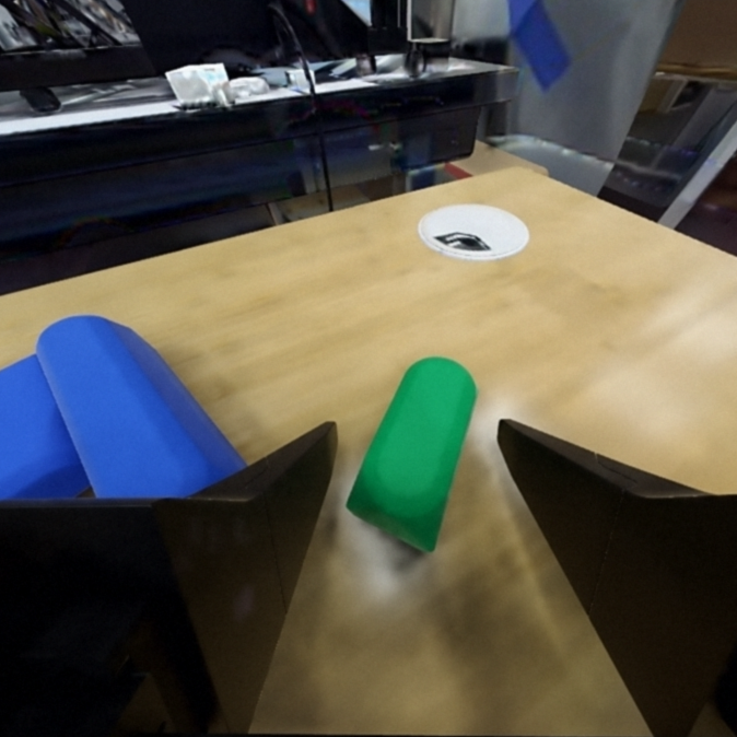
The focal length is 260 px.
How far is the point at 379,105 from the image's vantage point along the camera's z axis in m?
0.297

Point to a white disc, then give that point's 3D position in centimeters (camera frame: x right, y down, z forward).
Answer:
(482, 220), at (10.6, -13.3, 22.5)

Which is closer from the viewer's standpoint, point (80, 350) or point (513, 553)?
point (513, 553)

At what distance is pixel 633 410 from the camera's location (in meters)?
0.116

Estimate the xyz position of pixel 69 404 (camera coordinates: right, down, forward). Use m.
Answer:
(-0.102, 0.012, 0.101)

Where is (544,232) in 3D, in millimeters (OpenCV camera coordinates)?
(153, -117, 211)

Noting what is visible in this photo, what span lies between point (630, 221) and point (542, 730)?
0.326 metres

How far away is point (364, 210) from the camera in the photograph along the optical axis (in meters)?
0.258

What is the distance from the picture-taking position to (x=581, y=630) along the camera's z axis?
7.8 cm

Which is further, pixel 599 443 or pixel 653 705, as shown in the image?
pixel 599 443

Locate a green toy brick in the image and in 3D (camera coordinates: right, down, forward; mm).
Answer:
(408, 482), at (12, 32, 72)

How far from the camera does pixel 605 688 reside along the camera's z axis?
0.071 m

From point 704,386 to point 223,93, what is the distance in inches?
16.64

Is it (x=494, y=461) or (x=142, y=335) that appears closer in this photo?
(x=494, y=461)

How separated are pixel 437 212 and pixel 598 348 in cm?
18.0

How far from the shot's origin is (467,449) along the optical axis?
11.4cm

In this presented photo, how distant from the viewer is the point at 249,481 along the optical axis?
0.207 ft

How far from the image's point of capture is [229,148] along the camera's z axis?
0.923 ft

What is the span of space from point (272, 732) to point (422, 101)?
1.607ft
